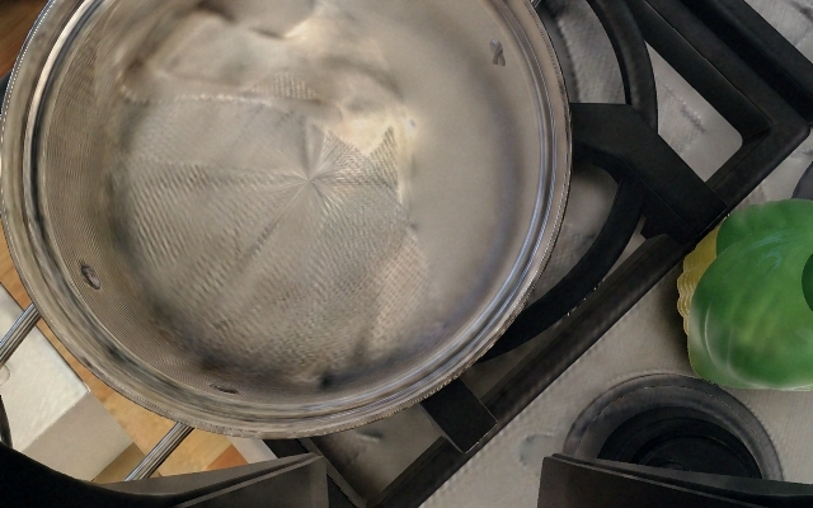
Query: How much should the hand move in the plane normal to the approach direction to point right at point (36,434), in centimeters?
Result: left by 9.5, then down by 4.7
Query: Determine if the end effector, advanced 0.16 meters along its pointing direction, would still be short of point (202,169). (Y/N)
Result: N.
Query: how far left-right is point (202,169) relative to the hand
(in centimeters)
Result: left by 4.6
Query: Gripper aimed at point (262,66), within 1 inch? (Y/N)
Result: N.
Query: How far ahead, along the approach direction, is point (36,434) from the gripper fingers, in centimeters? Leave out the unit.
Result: 5.9
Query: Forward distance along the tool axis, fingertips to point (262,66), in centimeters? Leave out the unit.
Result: 7.9
